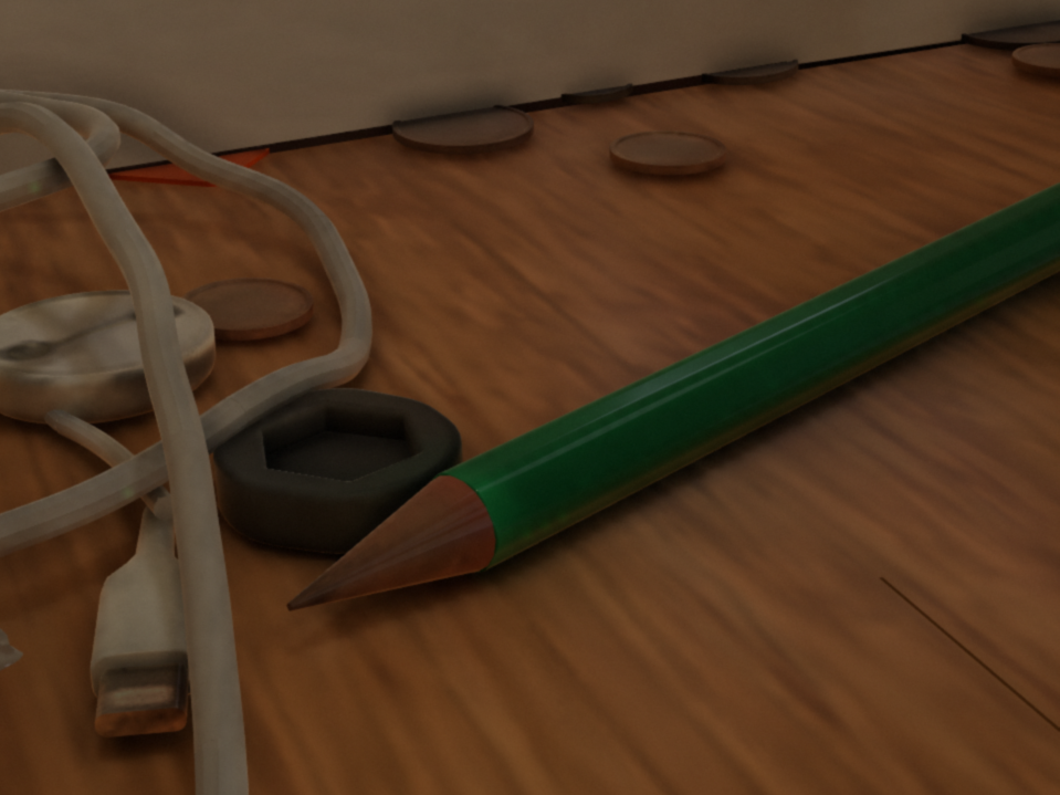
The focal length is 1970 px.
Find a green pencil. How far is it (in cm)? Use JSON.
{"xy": [557, 458], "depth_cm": 20.7}
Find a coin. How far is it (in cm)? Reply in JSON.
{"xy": [662, 153], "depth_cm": 32.6}
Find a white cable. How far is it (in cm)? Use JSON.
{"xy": [76, 157], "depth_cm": 22.7}
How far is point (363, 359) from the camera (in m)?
0.250
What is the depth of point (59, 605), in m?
0.203
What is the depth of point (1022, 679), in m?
0.181
